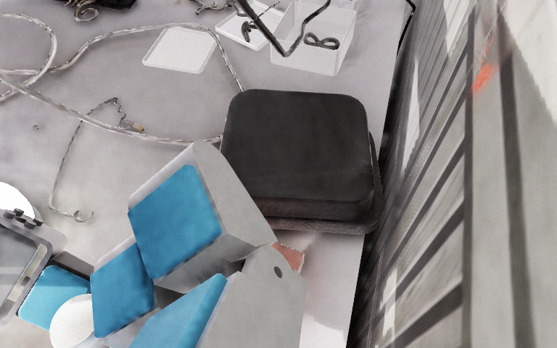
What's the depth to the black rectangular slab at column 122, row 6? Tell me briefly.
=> Around 38.7 cm.
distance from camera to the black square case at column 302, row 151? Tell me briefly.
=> About 24.7 cm from the camera.
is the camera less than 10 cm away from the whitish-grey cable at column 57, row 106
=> no
